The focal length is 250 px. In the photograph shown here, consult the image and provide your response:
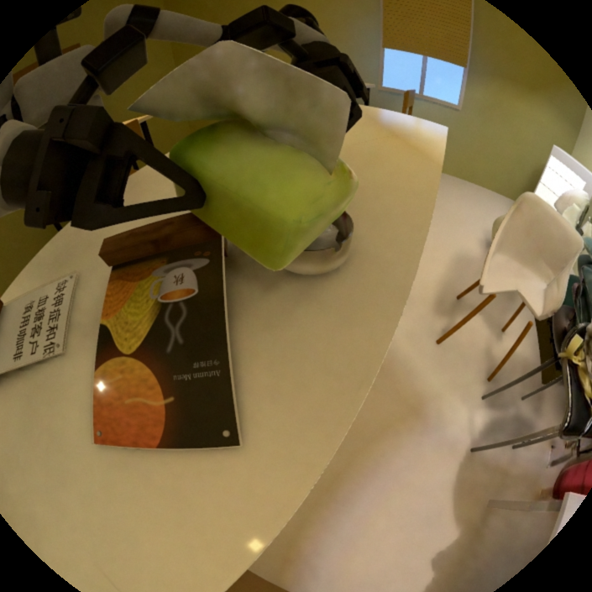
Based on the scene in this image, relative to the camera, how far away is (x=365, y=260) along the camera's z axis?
0.232 meters

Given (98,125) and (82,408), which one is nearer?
(98,125)

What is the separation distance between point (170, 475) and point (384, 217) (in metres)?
0.326

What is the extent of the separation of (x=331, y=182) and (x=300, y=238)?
0.041 metres

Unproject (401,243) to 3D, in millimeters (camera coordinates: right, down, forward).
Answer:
(114, -56, 246)

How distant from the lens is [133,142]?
102mm

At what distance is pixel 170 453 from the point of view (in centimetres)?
13.1

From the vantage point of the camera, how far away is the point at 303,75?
8.4 cm

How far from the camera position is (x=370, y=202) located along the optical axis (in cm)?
29.5

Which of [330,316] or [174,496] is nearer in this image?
[174,496]

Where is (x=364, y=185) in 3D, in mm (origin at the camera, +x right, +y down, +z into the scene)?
(99, -160, 324)

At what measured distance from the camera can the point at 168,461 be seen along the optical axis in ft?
0.419

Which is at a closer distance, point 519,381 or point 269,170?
point 269,170

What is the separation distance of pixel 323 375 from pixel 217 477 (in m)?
0.102

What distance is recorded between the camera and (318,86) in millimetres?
89

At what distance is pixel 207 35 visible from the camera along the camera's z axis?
293 mm

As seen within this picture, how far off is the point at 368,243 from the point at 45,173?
26.9 cm
